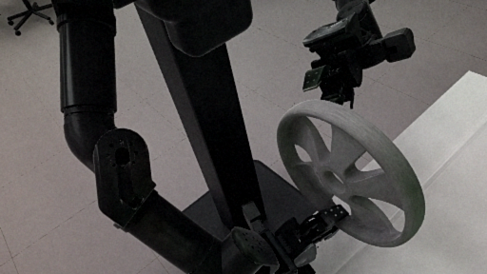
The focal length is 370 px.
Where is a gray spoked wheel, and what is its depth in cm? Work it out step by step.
Location: (355, 136)
Edge pixels: (289, 110), (414, 235)
Size in the image = √((414 − 289)² + (235 − 110)²) = 177 px
Physical size ≈ 27.3 cm
Depth = focal length × physical size / size in the image = 370 × 27.3 / 177 = 57.1 cm
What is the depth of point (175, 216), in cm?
58.9
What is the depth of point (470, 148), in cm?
101.8
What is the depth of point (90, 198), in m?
2.256
